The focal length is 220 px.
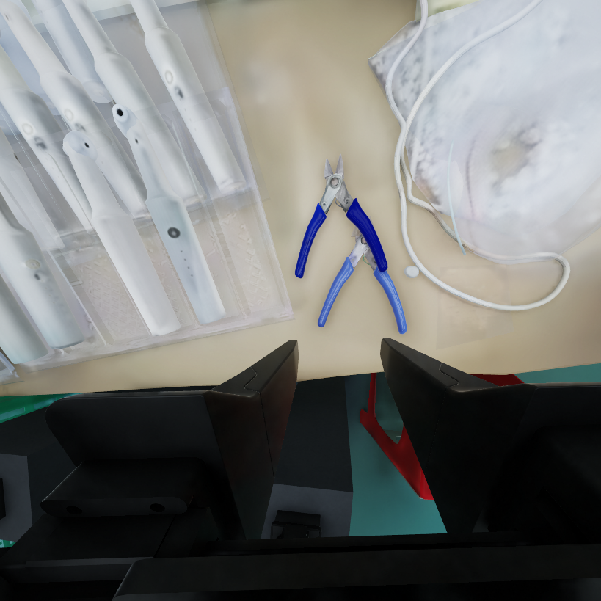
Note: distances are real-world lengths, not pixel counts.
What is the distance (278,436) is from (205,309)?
0.206 m

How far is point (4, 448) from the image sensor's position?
0.361 m

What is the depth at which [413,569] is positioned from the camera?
0.82 inches

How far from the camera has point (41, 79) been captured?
0.876 feet

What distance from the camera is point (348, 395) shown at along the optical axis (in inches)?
38.32

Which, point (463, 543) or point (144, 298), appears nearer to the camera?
point (463, 543)

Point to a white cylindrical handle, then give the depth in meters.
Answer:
(133, 255), 0.258 meters

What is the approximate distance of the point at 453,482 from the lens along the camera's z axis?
49 mm

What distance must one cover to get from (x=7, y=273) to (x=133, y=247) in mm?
129

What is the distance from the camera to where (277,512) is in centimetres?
26.7

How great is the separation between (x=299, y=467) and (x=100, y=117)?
46.9 cm

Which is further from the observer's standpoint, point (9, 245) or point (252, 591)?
point (9, 245)

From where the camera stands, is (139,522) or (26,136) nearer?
(139,522)

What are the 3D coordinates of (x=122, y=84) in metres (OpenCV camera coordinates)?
(-0.153, -0.187, 0.258)

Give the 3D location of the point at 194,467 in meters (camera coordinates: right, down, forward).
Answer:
(-0.019, 0.032, 0.041)

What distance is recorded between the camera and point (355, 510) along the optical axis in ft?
3.091

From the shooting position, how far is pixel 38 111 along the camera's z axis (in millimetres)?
280

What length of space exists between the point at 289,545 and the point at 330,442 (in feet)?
1.293
